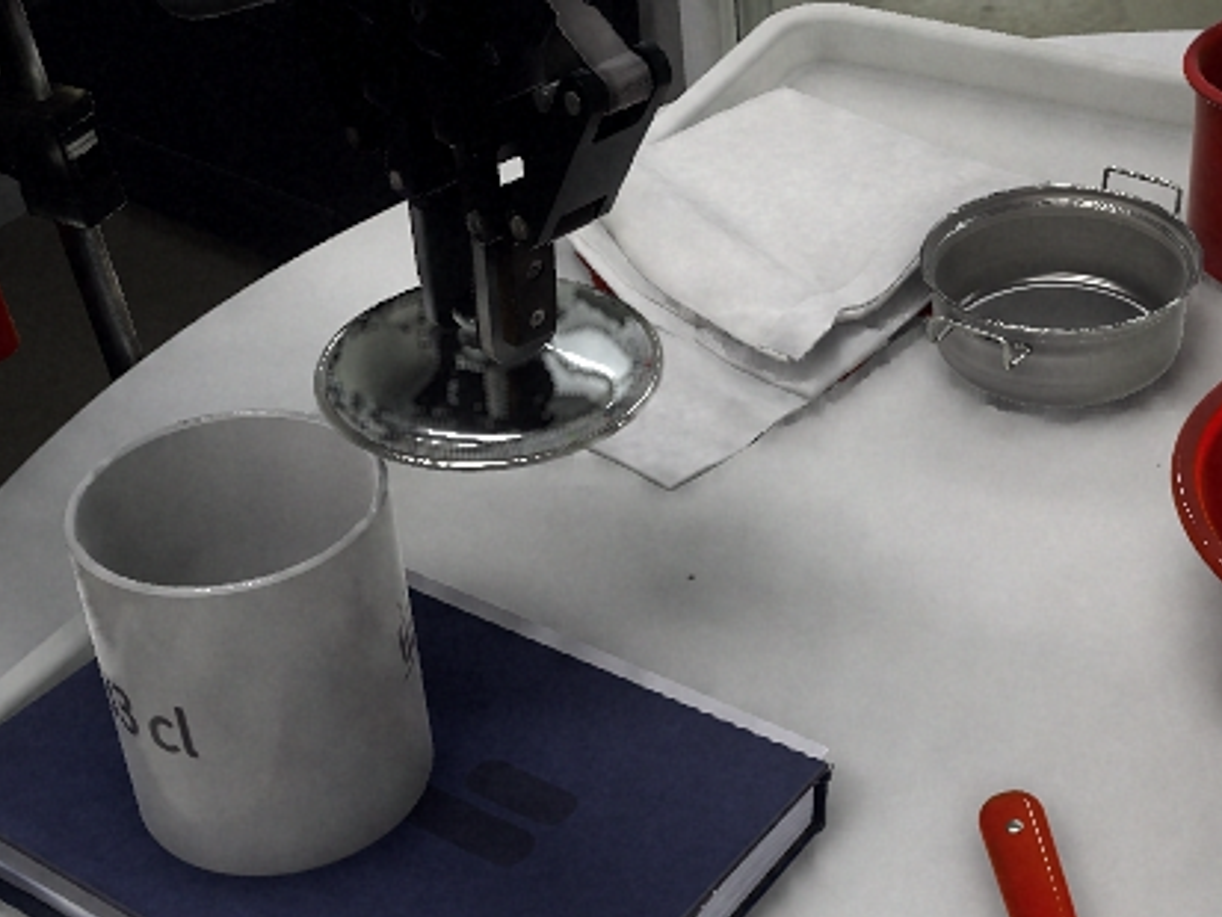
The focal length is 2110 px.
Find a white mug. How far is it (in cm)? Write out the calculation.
Pixel: (193, 557)
Edge pixels: (204, 415), (316, 866)
Apparent span = √((316 − 204)² + (866 − 415)²) = 465 px
Real span ≈ 12.3 cm
Depth = focal length × real span ÷ apparent span = 2110 × 12.3 ÷ 465 = 55.8 cm
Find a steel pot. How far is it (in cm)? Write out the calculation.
Pixel: (1096, 320)
Edge pixels: (929, 324), (1203, 262)
Apparent span = √((1203 − 929)² + (324 − 262)²) = 281 px
Real span ≈ 9.7 cm
Depth = focal length × real span ÷ apparent span = 2110 × 9.7 ÷ 281 = 72.8 cm
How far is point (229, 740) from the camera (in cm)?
52.7
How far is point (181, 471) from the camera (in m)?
0.57
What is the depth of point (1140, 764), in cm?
60.6
